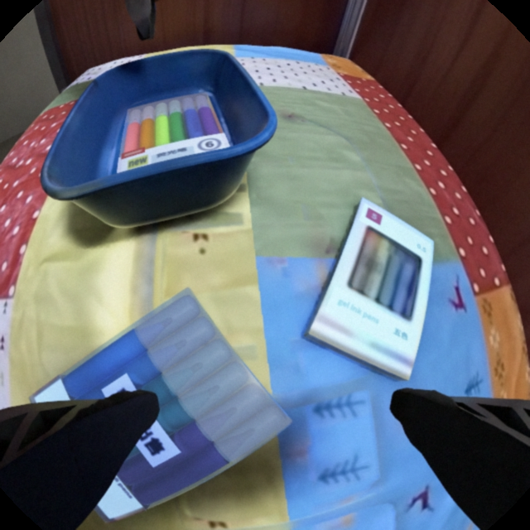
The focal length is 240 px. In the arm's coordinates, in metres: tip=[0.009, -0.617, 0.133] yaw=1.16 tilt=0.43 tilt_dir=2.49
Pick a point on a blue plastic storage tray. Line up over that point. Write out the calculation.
Blue plastic storage tray: at (94, 125)
Going straight down, the gripper lands at: (257, 407)
Gap right in the picture ≈ -0.170 m
Gap up in the picture ≈ 0.218 m
Picture right, in the arm's axes = (cos(yaw), sin(yaw)) = (cos(1.16), sin(1.16)) = (0.399, 0.917)
Picture up, in the arm's axes = (-sin(yaw), cos(yaw)) = (-0.917, 0.399)
Move = gap right × picture right + gap up × picture up = -0.170 × (0.399, 0.917) + 0.218 × (-0.917, 0.399) = (-0.268, -0.069) m
Goal = tip + move = (0.009, -0.617) + (-0.268, -0.069) = (-0.259, -0.686) m
Distance to move = √((-0.268)² + (-0.069)²) = 0.277 m
Already lined up (within 0.02 m)? 0.277 ≥ 0.02, so no
